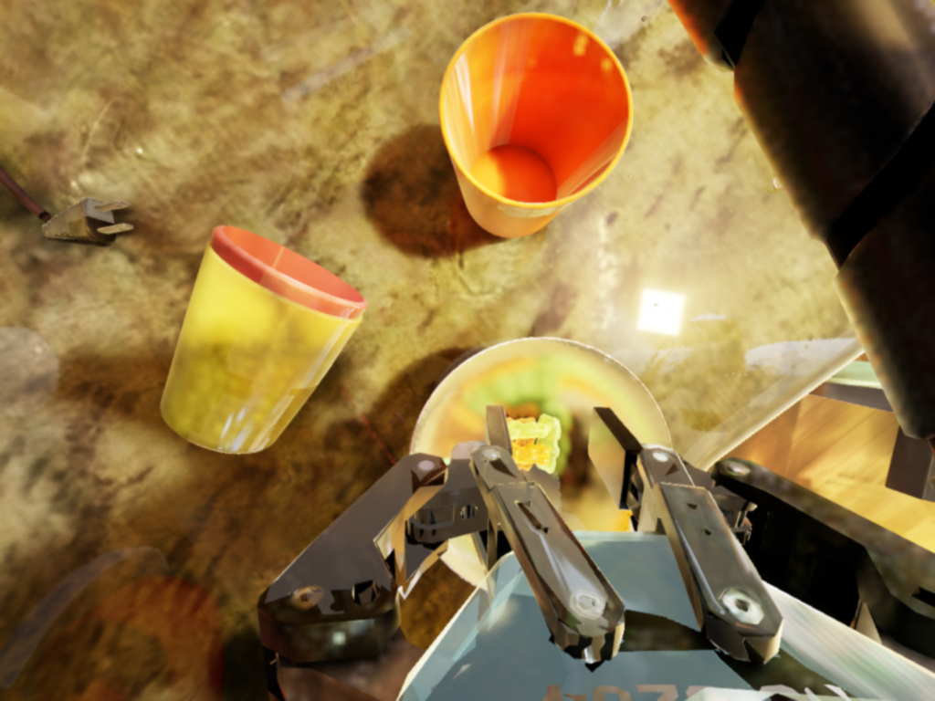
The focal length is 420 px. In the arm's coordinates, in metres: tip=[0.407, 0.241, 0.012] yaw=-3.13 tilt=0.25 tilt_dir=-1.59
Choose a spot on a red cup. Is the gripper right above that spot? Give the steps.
Red cup: pixel (289, 267)
Going straight down, the gripper lands at: (518, 401)
Error right in the picture ≈ -0.129 m
Error up in the picture ≈ 0.076 m
Picture right, in the arm's axes = (cos(yaw), sin(yaw)) = (cos(-3.13), sin(-3.13)) = (-1.000, -0.012)
Picture up, in the arm's axes = (-sin(yaw), cos(yaw)) = (0.012, -1.000)
Move = error right · picture right + error up · picture up = -0.129 · (-1.000, -0.012) + 0.076 · (0.012, -1.000) = (0.130, -0.074) m
Target = tip + move = (0.407, 0.241) + (0.130, -0.074) = (0.537, 0.167) m
Distance to move = √(0.130² + (-0.074)²) = 0.150 m
Lined up (within 0.02 m)? 0.150 ≥ 0.02, so no
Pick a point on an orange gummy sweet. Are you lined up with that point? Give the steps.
Orange gummy sweet: pixel (537, 451)
Going straight down, the gripper lands at: (518, 401)
Error right in the picture ≈ 0.009 m
Error up in the picture ≈ -0.024 m
Picture right, in the arm's axes = (cos(yaw), sin(yaw)) = (cos(-3.13), sin(-3.13)) = (-1.000, -0.012)
Picture up, in the arm's axes = (-sin(yaw), cos(yaw)) = (0.012, -1.000)
Move = error right · picture right + error up · picture up = 0.009 · (-1.000, -0.012) + (-0.024) · (0.012, -1.000) = (-0.009, 0.024) m
Target = tip + move = (0.407, 0.241) + (-0.009, 0.024) = (0.398, 0.265) m
Distance to move = √((-0.009)² + 0.024²) = 0.026 m
Lined up (within 0.02 m)? 0.026 ≥ 0.02, so no
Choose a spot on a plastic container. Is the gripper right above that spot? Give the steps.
Plastic container: pixel (562, 111)
Going straight down, the gripper lands at: (518, 401)
Error right in the picture ≈ 0.015 m
Error up in the picture ≈ 0.147 m
Picture right, in the arm's axes = (cos(yaw), sin(yaw)) = (cos(-3.13), sin(-3.13)) = (-1.000, -0.012)
Picture up, in the arm's axes = (-sin(yaw), cos(yaw)) = (0.012, -1.000)
Move = error right · picture right + error up · picture up = 0.015 · (-1.000, -0.012) + 0.147 · (0.012, -1.000) = (-0.013, -0.147) m
Target = tip + move = (0.407, 0.241) + (-0.013, -0.147) = (0.394, 0.094) m
Distance to move = √((-0.013)² + (-0.147)²) = 0.148 m
Lined up (within 0.02 m)? 0.148 ≥ 0.02, so no
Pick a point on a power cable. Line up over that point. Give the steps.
Power cable: pixel (94, 224)
Going straight down, the gripper lands at: (518, 401)
Error right in the picture ≈ -0.233 m
Error up in the picture ≈ 0.097 m
Picture right, in the arm's axes = (cos(yaw), sin(yaw)) = (cos(-3.13), sin(-3.13)) = (-1.000, -0.012)
Picture up, in the arm's axes = (-sin(yaw), cos(yaw)) = (0.012, -1.000)
Move = error right · picture right + error up · picture up = -0.233 · (-1.000, -0.012) + 0.097 · (0.012, -1.000) = (0.234, -0.094) m
Target = tip + move = (0.407, 0.241) + (0.234, -0.094) = (0.641, 0.147) m
Distance to move = √(0.234² + (-0.094)²) = 0.252 m
Lined up before moving (within 0.02 m)? 0.252 ≥ 0.02, so no
